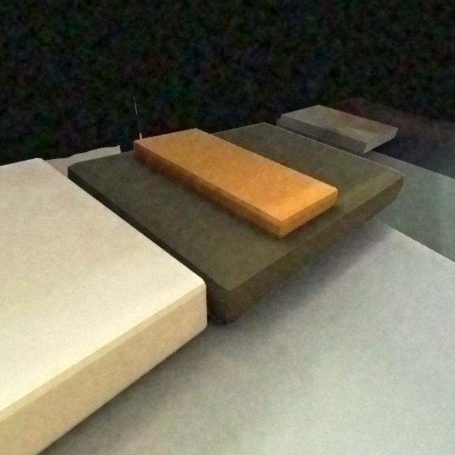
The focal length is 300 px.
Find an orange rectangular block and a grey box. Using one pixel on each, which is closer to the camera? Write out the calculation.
Orange rectangular block: at (226, 172), depth ≈ 16.5 cm
Grey box: at (329, 123), depth ≈ 34.7 cm
Compare the depths: 16.5 < 34.7
Answer: orange rectangular block
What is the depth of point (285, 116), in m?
0.357
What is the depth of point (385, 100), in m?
0.488
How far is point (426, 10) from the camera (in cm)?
40.1
